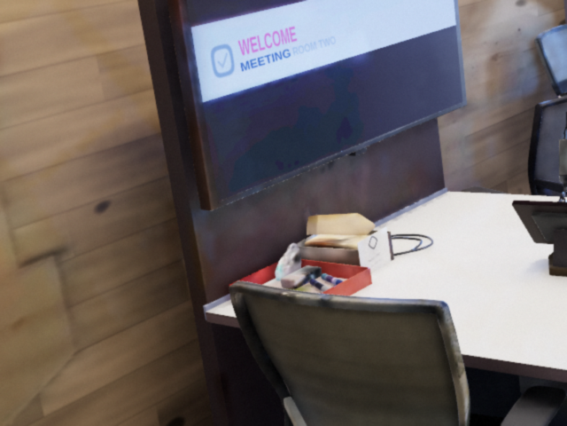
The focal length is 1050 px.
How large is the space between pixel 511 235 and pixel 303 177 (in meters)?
0.624

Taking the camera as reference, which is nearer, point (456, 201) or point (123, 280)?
point (123, 280)

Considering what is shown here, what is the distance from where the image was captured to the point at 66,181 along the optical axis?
280.4 centimetres

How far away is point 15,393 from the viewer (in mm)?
2724

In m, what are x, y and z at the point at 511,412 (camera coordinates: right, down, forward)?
(0.471, 0.411, 2.171)

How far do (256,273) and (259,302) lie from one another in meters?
0.827

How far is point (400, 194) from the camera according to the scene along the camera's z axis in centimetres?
342.9

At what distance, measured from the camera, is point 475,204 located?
3413 mm

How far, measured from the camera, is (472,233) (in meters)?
3.103

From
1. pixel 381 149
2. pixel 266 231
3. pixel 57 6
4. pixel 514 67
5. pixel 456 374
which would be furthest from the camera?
pixel 514 67

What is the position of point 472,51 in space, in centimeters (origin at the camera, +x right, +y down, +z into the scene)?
(76.5, -65.4, 424.8)

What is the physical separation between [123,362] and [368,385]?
114.1 cm

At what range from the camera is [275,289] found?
199.1 centimetres

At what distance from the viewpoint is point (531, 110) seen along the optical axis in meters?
4.626

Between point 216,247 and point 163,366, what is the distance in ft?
1.629

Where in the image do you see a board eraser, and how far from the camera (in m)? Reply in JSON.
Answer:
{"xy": [299, 277], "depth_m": 2.830}

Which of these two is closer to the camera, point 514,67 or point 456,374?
point 456,374

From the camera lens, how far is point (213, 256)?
2802mm
